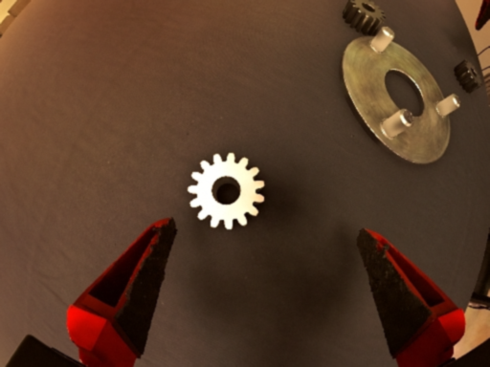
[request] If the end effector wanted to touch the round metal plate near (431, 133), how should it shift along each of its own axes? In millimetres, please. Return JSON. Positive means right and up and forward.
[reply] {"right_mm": 156, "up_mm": 49, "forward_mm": 77}
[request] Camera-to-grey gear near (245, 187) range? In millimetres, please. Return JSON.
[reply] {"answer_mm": 118}
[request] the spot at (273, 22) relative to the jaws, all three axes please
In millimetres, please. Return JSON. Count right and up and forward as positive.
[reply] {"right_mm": 8, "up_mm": 137, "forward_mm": 129}
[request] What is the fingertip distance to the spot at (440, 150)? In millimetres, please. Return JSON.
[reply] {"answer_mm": 184}
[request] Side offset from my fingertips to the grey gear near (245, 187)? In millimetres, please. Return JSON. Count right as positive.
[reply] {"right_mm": -13}
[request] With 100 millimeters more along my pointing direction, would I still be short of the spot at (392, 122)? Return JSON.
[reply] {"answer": false}
